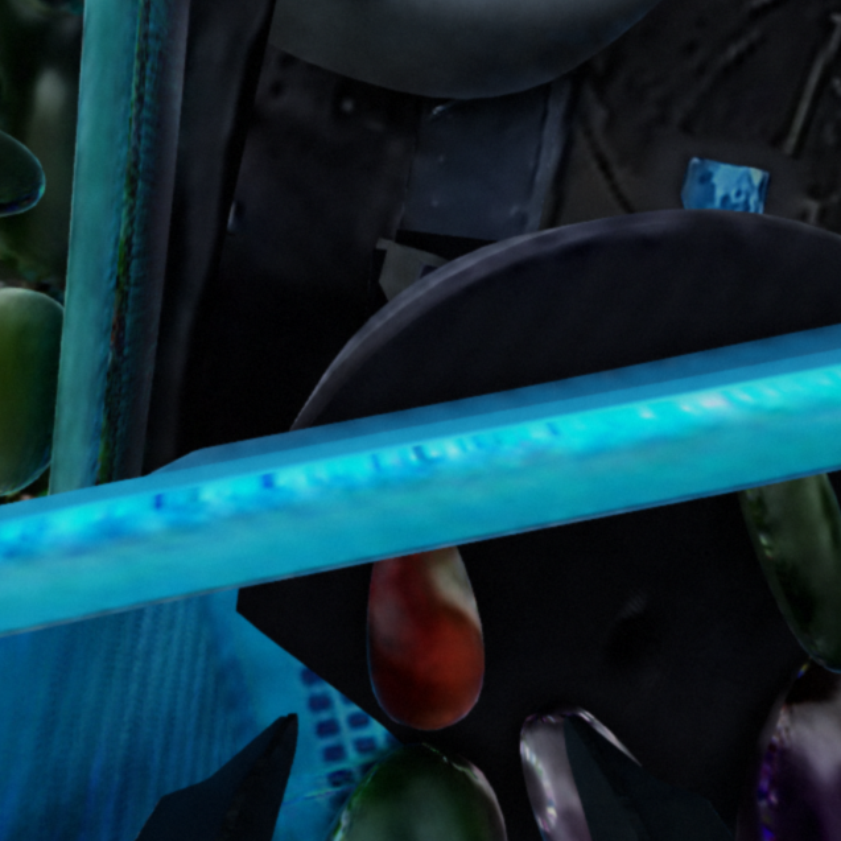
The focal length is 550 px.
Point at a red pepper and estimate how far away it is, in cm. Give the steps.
Position in the image: (409, 647)
Opposite edges: (367, 653), (481, 630)
Apparent size = sqrt((481 - 367)^2 + (653 - 630)^2) = 116 px
True size ≈ 3.3 cm
Distance from the camera = focal length * true size / apparent size = 550 * 3.3 / 116 = 15.6 cm
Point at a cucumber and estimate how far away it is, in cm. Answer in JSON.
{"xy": [800, 528], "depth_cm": 16.0}
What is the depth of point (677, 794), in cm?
8.4
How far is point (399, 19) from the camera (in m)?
0.382
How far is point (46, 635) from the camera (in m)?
0.112
